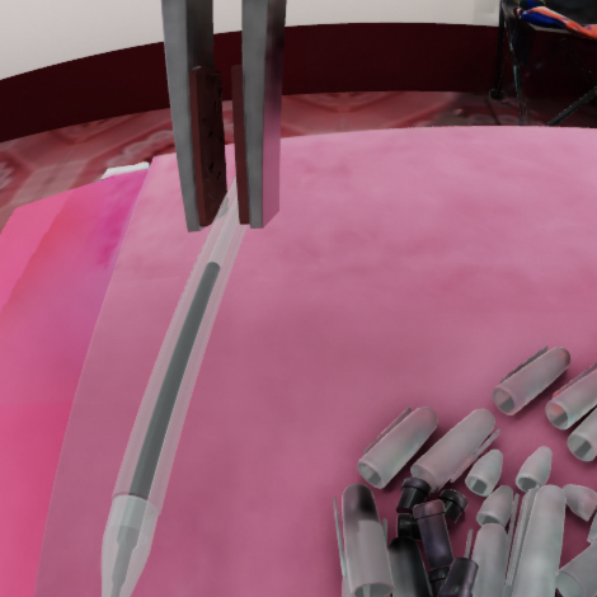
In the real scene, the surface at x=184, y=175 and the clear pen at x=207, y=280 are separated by 0.034 m, point to point.
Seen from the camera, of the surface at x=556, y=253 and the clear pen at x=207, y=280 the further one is the surface at x=556, y=253.
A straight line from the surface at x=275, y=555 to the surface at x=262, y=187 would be 0.100 m long.
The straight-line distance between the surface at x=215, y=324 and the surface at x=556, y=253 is 0.151 m.
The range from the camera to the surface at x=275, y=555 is 0.152 m.
